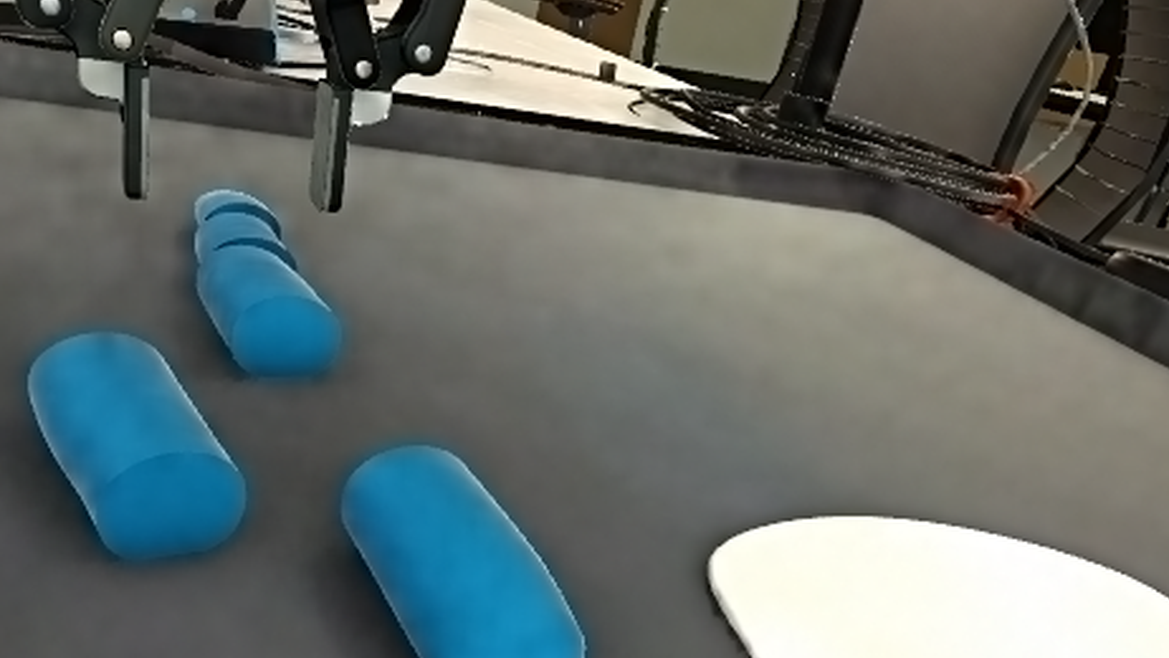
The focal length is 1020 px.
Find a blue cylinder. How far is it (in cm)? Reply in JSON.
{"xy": [494, 649], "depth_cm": 15.9}
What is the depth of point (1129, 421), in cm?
36.7
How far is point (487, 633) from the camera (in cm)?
16.0
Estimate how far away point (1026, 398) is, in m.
0.371
